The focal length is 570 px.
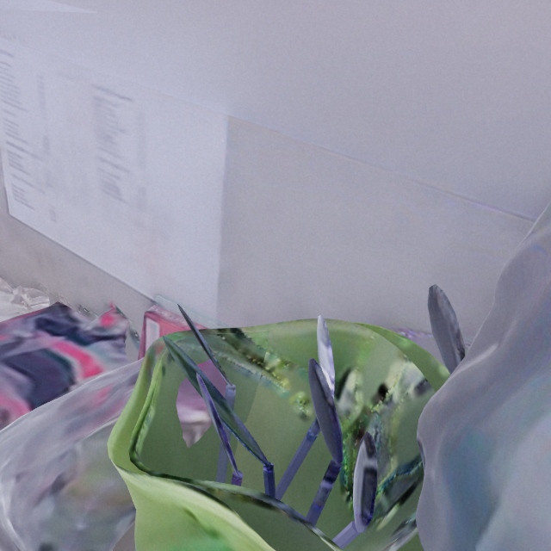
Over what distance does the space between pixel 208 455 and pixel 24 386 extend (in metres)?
0.21

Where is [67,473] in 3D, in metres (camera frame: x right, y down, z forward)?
(-0.115, 0.109, 0.318)

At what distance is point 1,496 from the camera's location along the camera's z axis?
0.35 m

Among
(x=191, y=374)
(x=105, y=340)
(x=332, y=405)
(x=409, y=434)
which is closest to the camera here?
(x=332, y=405)

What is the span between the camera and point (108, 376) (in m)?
0.44

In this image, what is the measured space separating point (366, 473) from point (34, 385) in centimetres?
34.5

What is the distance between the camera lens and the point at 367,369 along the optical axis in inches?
12.49

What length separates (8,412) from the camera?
45.9cm

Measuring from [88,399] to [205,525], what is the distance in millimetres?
197

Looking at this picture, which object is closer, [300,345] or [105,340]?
[300,345]

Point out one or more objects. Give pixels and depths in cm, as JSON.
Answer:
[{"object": "utensil", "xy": [329, 429], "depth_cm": 26.0}]

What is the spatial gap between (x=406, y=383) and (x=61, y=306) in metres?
0.39

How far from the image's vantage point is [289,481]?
338 mm

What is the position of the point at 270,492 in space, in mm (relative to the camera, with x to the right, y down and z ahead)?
(-3, 118, 312)

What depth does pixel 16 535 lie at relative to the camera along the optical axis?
12.83 inches

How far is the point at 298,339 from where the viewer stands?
34.3 centimetres

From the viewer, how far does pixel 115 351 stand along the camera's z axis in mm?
519

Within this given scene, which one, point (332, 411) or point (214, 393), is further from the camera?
point (214, 393)
